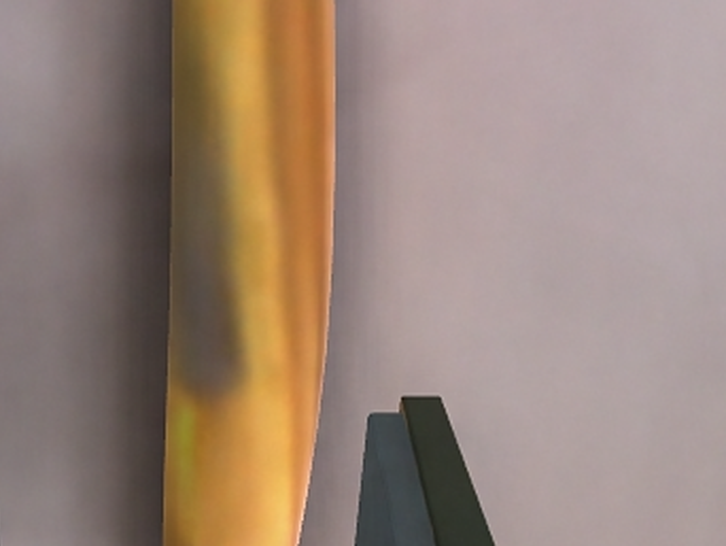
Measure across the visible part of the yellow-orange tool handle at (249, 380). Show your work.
True size: about 1.7 cm
Opposite edges: (168, 379), (322, 382)
Size in pixels = sqrt((322 - 168)^2 + (382 - 379)^2) = 154 px
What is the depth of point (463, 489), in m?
0.12
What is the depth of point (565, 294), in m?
0.17
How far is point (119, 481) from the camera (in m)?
0.19
